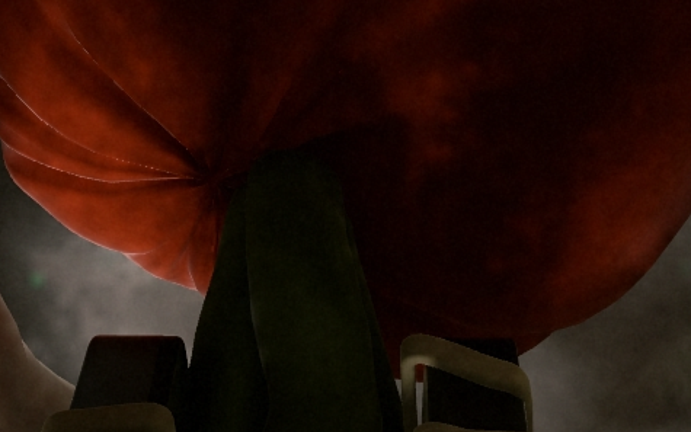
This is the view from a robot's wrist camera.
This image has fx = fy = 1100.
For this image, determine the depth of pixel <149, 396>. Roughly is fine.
Approximately 8 centimeters
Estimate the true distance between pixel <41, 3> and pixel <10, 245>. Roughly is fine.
Approximately 10 centimeters
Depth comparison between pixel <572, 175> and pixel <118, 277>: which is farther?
Pixel <118, 277>
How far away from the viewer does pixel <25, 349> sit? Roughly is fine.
Approximately 12 centimeters
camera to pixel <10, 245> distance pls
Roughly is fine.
Approximately 17 centimeters
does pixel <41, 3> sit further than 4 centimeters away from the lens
Yes
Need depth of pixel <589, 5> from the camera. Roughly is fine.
Approximately 8 centimeters
